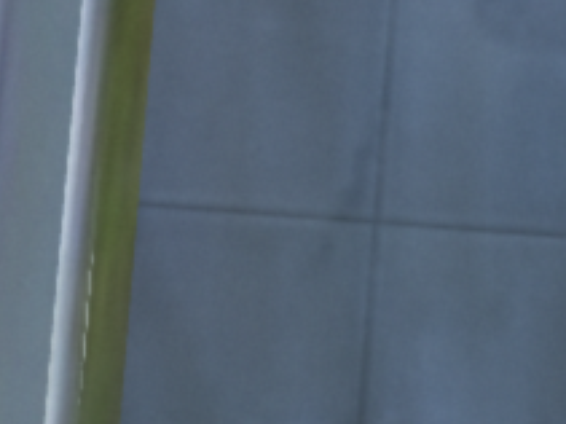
the point at x=250, y=205 observed depth - 261 millimeters
depth at the point at x=382, y=9 - 261 millimeters
depth to the point at x=135, y=296 - 261 millimeters
the point at x=419, y=299 distance from lens - 257 millimeters
camera range to the point at x=229, y=111 - 262 millimeters
camera range to the point at x=274, y=87 - 262 millimeters
